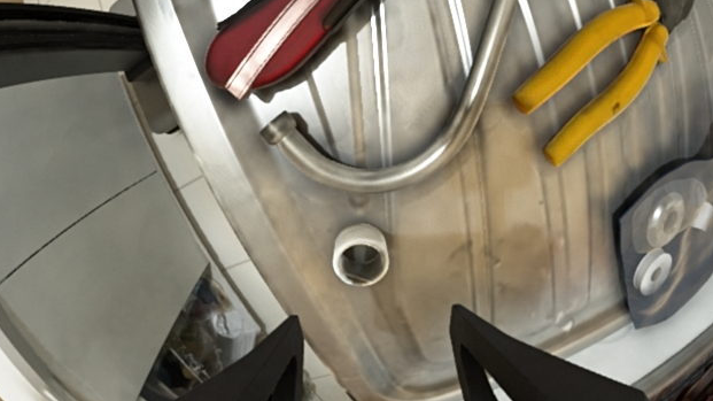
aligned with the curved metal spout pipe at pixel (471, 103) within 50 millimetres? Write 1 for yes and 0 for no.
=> 0
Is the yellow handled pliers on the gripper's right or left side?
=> Right.
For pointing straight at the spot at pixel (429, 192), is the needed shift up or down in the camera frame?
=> Up.
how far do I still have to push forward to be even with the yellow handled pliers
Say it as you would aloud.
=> Sixty-six millimetres.
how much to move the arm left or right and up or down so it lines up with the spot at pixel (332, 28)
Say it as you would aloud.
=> Left by sixteen millimetres, then up by one hundred six millimetres.
